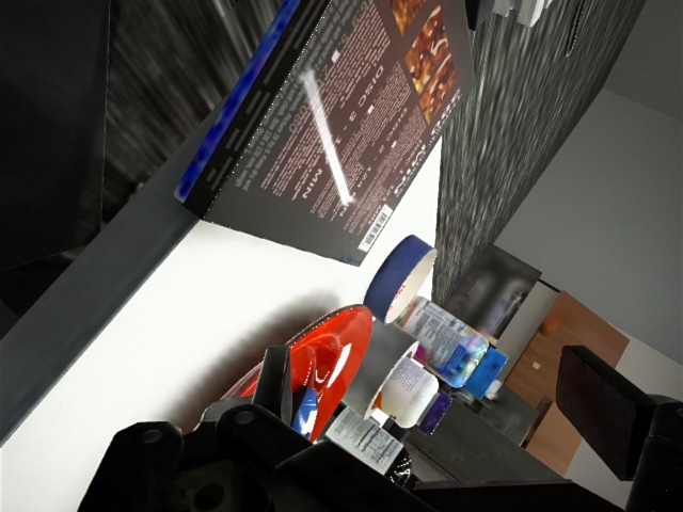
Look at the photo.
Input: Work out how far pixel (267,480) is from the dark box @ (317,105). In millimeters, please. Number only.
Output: 125
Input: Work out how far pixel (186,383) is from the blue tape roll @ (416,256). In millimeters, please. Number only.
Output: 233
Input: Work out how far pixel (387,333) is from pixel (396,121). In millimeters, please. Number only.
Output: 302
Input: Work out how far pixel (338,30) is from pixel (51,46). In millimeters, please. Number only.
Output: 759
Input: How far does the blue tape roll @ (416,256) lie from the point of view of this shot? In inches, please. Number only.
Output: 16.4
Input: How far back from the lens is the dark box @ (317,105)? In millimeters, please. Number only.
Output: 170
